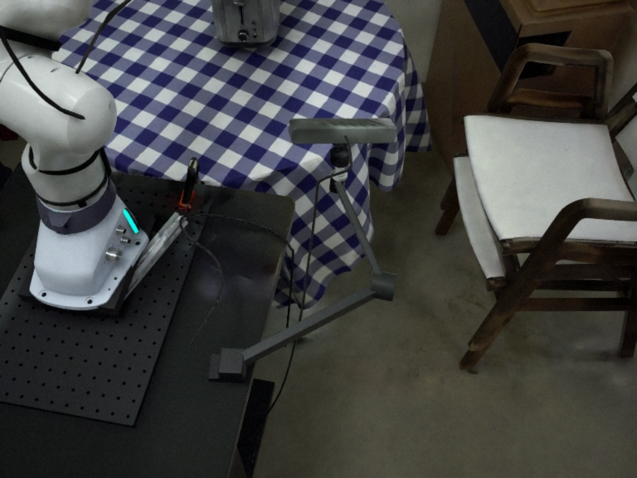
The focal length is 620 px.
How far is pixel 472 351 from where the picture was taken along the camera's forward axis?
179.8 centimetres

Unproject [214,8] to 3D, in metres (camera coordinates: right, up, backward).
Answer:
(-0.246, 0.544, -1.470)

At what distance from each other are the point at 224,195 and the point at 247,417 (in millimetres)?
731

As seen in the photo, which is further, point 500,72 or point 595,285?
point 500,72

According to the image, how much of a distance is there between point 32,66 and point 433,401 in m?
1.437

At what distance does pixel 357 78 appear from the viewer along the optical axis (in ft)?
5.007

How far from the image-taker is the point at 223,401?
3.285 ft

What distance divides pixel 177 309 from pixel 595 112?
1293mm

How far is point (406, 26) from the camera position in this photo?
2.270m

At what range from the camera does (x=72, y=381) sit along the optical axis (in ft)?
3.301

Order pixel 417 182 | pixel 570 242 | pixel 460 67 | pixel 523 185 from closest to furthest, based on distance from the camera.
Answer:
pixel 570 242
pixel 523 185
pixel 460 67
pixel 417 182

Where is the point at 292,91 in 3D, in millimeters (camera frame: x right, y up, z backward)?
(-63, 355, -1499)

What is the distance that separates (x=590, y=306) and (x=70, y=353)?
4.094 ft

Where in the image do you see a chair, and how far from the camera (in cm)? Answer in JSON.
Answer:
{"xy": [582, 193], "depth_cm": 158.6}

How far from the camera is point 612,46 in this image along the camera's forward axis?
1749 millimetres

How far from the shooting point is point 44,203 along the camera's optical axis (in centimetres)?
97.5

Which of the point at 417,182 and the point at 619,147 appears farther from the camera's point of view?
the point at 417,182

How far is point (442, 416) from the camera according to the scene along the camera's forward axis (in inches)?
71.21
